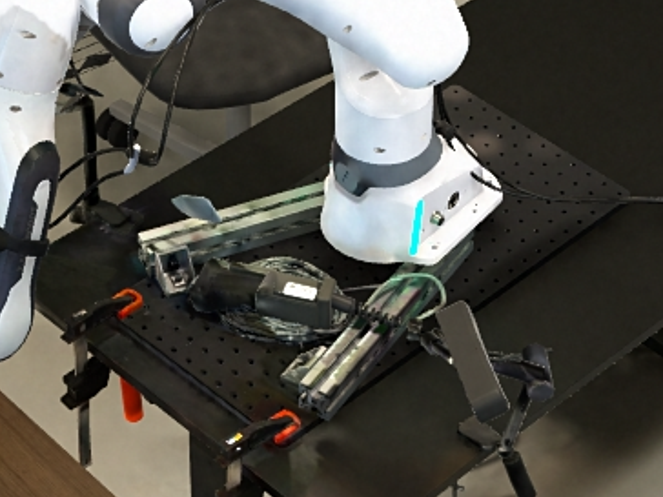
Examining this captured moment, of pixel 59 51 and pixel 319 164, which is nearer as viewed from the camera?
pixel 59 51

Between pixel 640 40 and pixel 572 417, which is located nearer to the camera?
pixel 640 40

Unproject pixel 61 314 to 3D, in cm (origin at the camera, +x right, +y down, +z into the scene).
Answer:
(-31.4, 7.6, 289.2)

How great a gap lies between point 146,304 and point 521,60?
26.53 inches

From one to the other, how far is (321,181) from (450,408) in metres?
0.398

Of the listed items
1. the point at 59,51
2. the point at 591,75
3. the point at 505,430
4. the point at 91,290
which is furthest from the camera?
the point at 591,75

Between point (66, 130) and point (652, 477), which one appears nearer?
point (652, 477)

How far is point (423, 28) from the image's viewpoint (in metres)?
2.589

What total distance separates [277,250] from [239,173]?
6.53 inches

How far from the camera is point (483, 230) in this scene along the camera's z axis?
2986mm

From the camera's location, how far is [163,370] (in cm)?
282.7

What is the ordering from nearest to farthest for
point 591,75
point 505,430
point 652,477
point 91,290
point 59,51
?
point 59,51 → point 505,430 → point 91,290 → point 591,75 → point 652,477

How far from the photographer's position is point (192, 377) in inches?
110.35

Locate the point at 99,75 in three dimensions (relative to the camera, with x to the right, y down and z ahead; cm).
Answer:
(-41.4, -30.8, 442.7)

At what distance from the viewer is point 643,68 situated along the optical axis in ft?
10.661

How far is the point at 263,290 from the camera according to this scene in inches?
110.25

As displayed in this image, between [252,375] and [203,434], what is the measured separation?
0.300 feet

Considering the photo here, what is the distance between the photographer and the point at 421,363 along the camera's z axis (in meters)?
2.841

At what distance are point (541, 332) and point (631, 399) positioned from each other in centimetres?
101.4

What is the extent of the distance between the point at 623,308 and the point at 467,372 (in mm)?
542

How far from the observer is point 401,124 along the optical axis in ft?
9.031

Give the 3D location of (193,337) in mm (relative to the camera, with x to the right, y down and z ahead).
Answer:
(-157, 102, 2843)

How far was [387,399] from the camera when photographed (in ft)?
9.178
